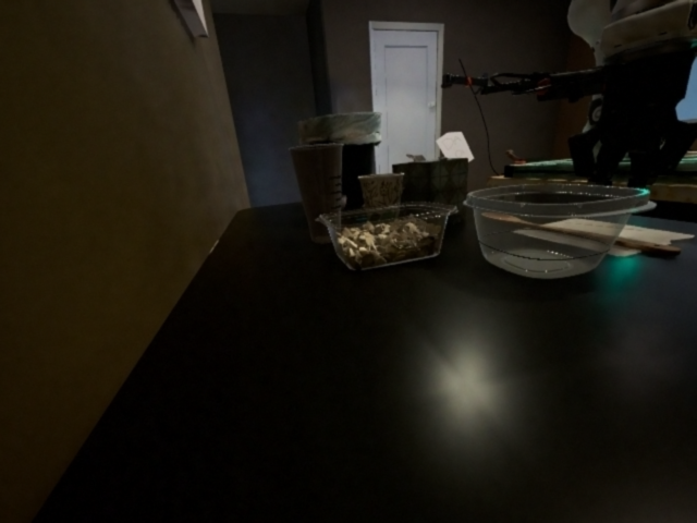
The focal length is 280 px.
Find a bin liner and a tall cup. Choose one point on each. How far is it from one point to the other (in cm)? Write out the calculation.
Bin liner: pixel (343, 131), depth ≈ 81.8 cm
Tall cup: pixel (319, 173), depth ≈ 46.9 cm
Offset across the image ≈ 23.9 cm
Depth offset = 81.8 - 46.9 = 34.9 cm
Straight-line distance = sqrt(offset across the image^2 + depth offset^2) = sqrt(23.9^2 + 34.9^2) = 42.3 cm
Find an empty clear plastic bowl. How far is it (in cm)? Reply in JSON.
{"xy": [523, 215], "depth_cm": 27.6}
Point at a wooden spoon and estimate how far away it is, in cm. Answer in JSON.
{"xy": [667, 248], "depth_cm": 33.7}
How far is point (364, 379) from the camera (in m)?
0.191
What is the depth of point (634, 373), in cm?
17.7
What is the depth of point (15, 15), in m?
0.179
